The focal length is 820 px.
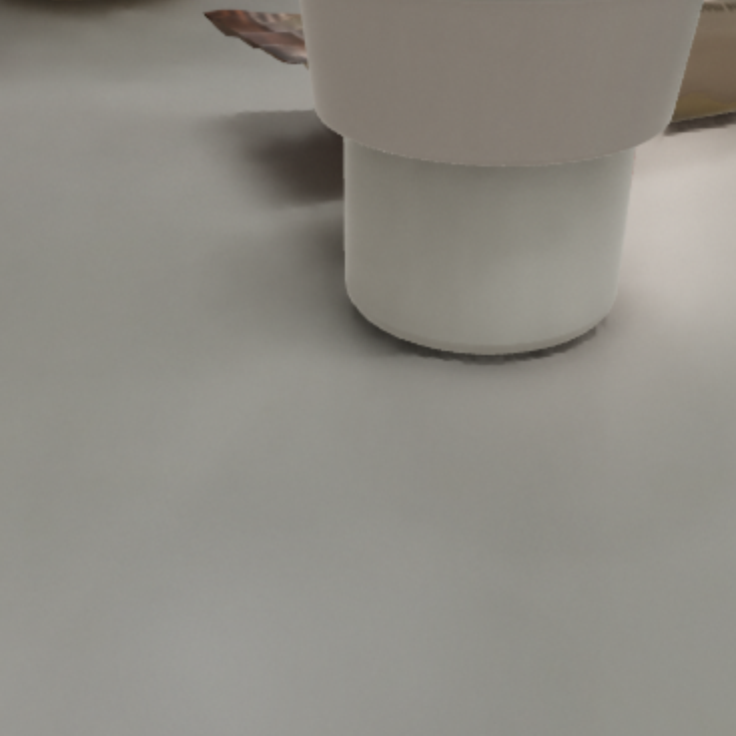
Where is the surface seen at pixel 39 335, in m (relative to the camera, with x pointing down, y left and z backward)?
(-0.005, 0.057, -0.146)

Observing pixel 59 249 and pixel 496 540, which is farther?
pixel 59 249

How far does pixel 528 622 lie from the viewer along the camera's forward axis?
0.090m

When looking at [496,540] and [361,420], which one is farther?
[361,420]

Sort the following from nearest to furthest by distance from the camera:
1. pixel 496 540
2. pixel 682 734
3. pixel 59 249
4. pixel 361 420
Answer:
pixel 682 734 → pixel 496 540 → pixel 361 420 → pixel 59 249

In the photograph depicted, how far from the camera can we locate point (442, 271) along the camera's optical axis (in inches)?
5.04

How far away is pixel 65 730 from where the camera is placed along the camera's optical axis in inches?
3.18

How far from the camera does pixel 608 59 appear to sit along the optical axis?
0.350 feet

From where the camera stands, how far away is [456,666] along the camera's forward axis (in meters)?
0.085

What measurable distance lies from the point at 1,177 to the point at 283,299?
0.316 feet

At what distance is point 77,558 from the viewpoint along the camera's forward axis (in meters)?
0.101

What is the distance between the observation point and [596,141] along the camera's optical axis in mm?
113

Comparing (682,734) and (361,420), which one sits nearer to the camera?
(682,734)

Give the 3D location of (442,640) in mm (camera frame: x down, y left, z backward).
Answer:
(31, -8, -88)

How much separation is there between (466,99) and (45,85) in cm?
20.7

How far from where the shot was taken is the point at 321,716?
0.265 feet

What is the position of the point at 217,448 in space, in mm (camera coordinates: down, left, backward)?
(12, 22, -119)

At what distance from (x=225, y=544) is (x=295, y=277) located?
0.072 m

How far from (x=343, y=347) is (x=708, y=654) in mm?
77

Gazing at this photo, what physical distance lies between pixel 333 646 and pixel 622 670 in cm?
3.2

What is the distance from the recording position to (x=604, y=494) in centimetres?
10.7

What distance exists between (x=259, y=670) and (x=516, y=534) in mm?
36

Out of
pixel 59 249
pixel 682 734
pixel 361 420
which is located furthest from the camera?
pixel 59 249
